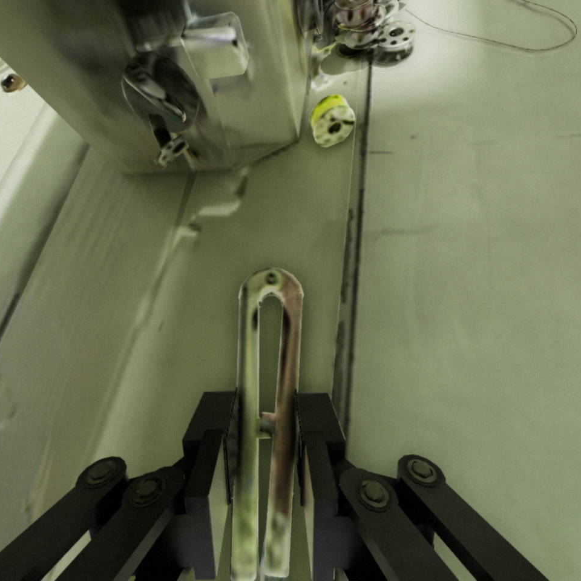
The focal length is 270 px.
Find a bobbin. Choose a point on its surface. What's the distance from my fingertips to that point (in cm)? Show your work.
Where the fingertips would meet: pixel (267, 406), depth ≈ 7.7 cm
Bobbin: pixel (330, 114), depth ≈ 12.5 cm
Ahead = object depth − fingertip depth = 12.5 − 7.7 = 4.8 cm
Right of the fingertips ≈ 2.8 cm
Down from the fingertips ≈ -11.3 cm
Total distance = √(ahead² + right² + down²) = √(4.8² + 2.8² + (-11.3)²) = 12.6 cm
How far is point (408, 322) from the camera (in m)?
0.105
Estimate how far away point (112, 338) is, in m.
0.132
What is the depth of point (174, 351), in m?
0.122
